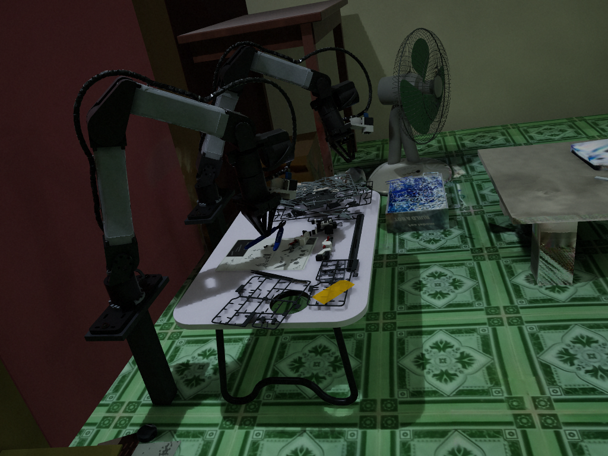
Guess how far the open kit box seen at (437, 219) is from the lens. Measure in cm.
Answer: 163.3cm
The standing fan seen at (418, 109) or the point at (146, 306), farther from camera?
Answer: The standing fan seen at (418, 109)
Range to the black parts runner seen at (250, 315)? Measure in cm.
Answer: 92.9cm
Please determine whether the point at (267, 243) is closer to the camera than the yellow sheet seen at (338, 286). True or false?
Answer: False
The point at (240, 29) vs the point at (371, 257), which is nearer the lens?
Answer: The point at (371, 257)
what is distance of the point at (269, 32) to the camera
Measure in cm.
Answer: 165.9cm
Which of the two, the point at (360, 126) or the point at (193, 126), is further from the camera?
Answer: The point at (360, 126)
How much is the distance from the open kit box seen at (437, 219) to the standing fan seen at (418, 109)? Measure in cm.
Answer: 48.2cm
